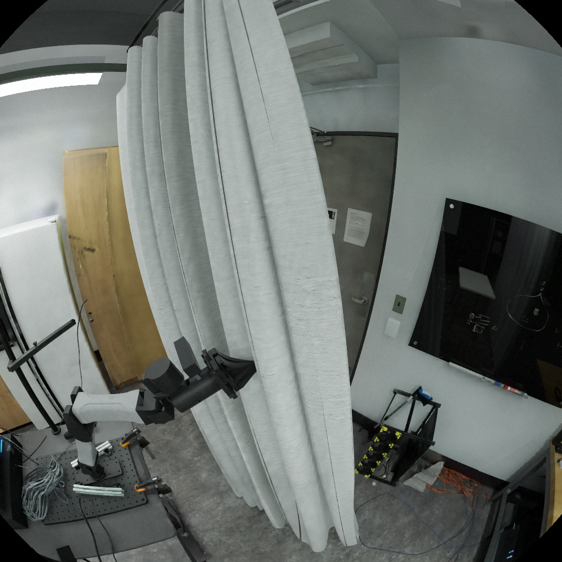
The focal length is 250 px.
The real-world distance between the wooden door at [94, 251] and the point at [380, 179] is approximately seven feet.
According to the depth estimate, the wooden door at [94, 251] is five feet from the camera.
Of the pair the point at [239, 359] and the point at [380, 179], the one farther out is the point at [380, 179].
